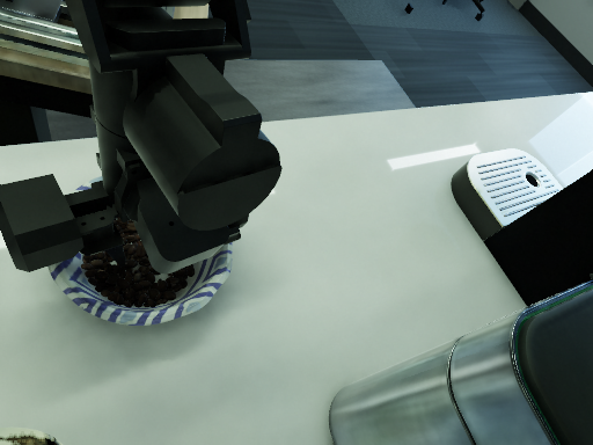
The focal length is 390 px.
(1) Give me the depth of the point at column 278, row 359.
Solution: About 14.4 inches
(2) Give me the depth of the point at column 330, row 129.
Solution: About 22.3 inches
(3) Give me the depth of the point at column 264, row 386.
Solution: About 13.7 inches
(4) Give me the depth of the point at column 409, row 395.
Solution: About 10.0 inches
